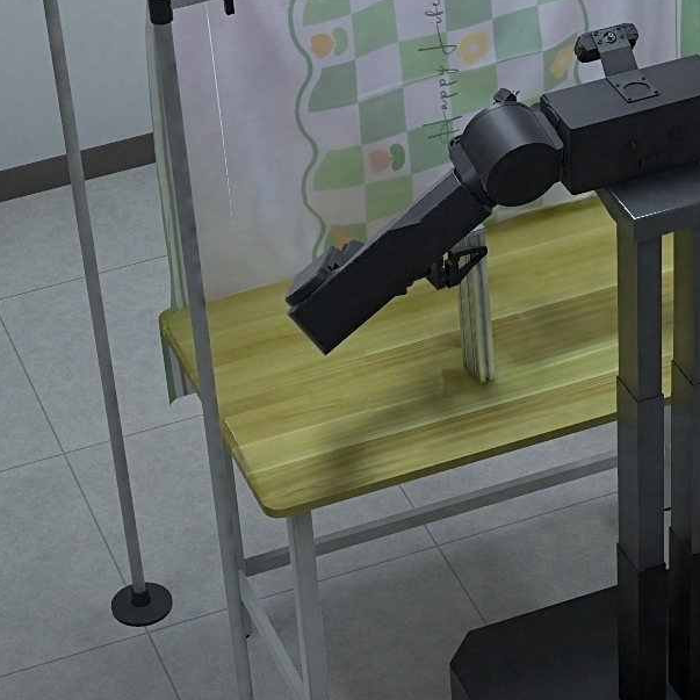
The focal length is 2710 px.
Depth of the silver aluminium post at (473, 332) from the viewer?
a: 2.45 metres
b: 4.52 metres
=> b: 4.52 metres
Estimate depth: pixel (264, 493).
a: 6.52 metres
b: 4.36 metres
=> b: 4.36 metres
What's the distance to pixel (373, 245) from the camera position?
a: 4.01 metres
b: 8.72 metres
c: 1.84 metres
d: 18.98 metres
=> a: 4.01 metres
Looking at this photo, what's the depth of pixel (510, 192)?
a: 7.90 metres
b: 2.01 metres
c: 3.98 metres
=> c: 3.98 metres
What's the depth of pixel (312, 457) in this frame?
a: 2.47 metres
b: 0.77 metres
c: 1.38 metres
d: 4.42 metres
=> d: 4.42 metres
Report the depth value at pixel (316, 486).
a: 4.36 metres
b: 2.83 metres
=> a: 4.36 metres
